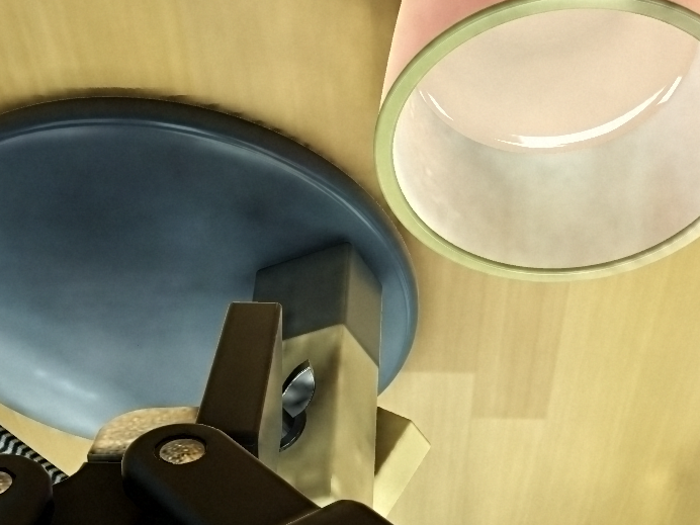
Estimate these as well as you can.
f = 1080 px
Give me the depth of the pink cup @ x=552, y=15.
20.0 cm

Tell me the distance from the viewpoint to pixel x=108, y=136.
26.2 cm

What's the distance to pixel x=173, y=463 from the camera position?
10.9 cm

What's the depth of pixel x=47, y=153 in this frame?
26.7 cm

